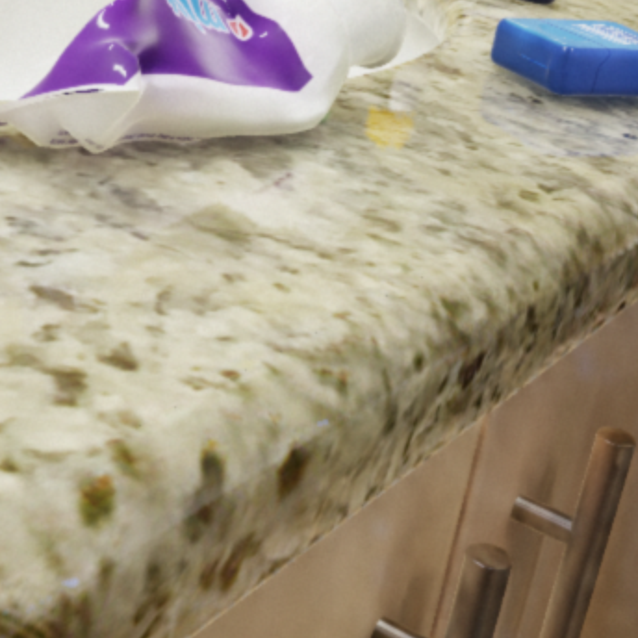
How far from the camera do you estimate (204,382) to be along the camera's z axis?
22.7cm

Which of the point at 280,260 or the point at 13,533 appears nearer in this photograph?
the point at 13,533

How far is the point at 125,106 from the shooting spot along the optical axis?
0.288m

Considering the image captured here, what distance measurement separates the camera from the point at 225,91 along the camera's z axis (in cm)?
32.7

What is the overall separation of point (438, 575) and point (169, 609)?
23.2 cm

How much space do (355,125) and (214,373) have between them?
0.505ft

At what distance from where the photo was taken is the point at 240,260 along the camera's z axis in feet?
0.901

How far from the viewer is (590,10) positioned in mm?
577

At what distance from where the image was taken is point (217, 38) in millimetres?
346

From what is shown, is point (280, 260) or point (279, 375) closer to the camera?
point (279, 375)

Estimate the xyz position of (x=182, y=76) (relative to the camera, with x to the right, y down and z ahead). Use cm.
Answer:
(-3.0, -5.2, 31.8)

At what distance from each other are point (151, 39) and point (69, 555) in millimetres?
153

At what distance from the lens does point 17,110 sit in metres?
0.300

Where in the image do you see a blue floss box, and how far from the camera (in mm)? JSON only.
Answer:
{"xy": [633, 65], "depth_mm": 435}

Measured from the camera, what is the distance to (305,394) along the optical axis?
9.30 inches

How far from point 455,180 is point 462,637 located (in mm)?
119

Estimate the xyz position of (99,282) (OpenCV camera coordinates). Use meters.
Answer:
(-0.038, -0.006, 0.254)
